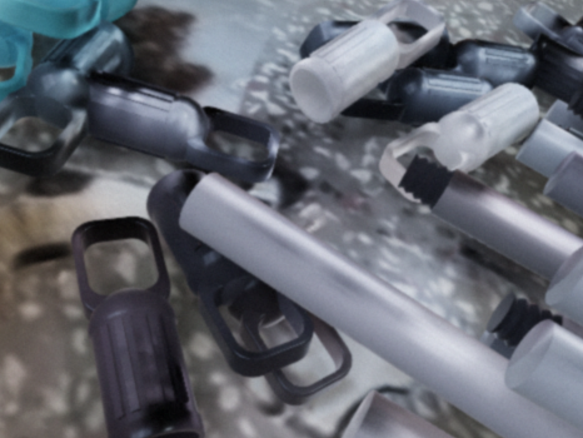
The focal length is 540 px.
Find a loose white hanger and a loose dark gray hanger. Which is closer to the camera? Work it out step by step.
Loose white hanger: pixel (481, 130), depth ≈ 23.0 cm
Loose dark gray hanger: pixel (60, 100), depth ≈ 20.3 cm
Depths: 20.3 < 23.0
Closer: loose dark gray hanger
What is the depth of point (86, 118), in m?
0.207
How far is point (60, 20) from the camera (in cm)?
19.4
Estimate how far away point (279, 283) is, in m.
0.162
